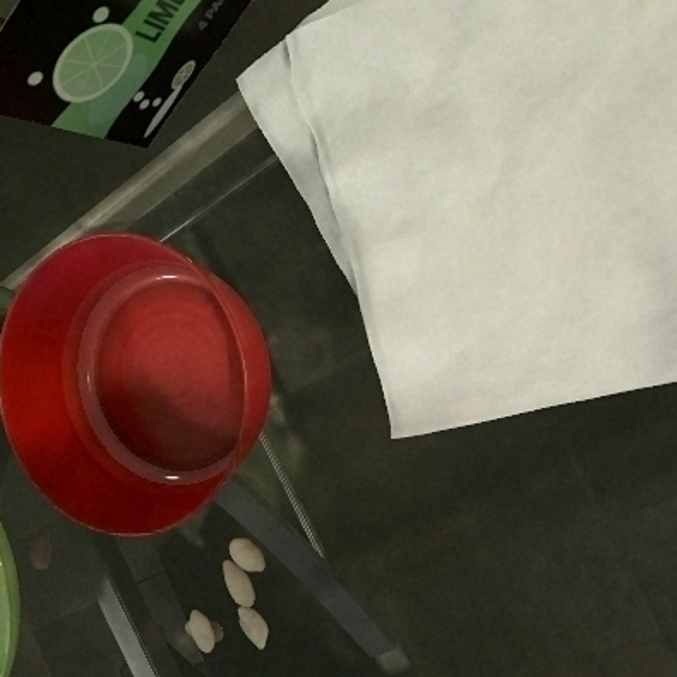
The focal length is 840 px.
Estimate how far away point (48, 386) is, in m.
0.374
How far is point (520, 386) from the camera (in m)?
0.302
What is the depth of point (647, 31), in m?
0.277
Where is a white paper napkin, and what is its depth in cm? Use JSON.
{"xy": [631, 38], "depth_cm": 28.0}
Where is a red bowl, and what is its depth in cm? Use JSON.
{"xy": [103, 419], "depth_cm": 38.8}
